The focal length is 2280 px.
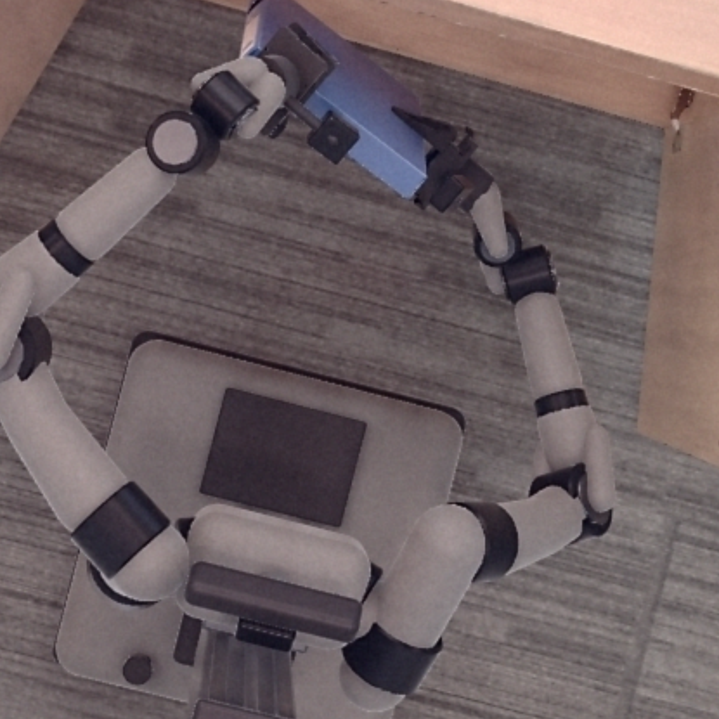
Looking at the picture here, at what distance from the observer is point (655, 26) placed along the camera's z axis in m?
2.430

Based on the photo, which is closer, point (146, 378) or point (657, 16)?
point (657, 16)

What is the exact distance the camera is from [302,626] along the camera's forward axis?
228.8 centimetres

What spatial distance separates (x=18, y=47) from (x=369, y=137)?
2.044 feet

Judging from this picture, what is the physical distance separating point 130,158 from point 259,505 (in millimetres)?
917

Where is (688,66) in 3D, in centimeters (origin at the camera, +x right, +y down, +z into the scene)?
(35.4, -31.5, 243.4)

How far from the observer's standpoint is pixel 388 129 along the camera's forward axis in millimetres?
2565

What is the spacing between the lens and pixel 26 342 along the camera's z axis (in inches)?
91.34

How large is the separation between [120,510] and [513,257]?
2.065ft

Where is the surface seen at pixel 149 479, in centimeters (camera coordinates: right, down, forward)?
(-28.6, 16.3, 312.1)

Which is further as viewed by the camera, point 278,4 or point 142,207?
point 278,4

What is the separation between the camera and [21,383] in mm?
2325

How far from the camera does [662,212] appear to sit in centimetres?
322.6

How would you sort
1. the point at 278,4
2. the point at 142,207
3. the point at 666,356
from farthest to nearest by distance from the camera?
1. the point at 666,356
2. the point at 278,4
3. the point at 142,207

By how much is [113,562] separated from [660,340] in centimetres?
109.3

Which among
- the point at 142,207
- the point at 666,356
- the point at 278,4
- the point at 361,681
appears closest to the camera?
the point at 142,207

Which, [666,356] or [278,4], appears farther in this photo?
[666,356]

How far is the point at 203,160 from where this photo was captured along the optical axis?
2.287 metres

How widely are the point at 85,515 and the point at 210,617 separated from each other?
201 millimetres

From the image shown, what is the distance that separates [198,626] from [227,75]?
98.0 centimetres

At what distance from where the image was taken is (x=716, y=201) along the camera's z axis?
285.1 centimetres

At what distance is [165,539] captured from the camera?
2.325 metres

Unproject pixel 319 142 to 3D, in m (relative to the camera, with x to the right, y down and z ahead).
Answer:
(-0.042, -0.227, 2.388)
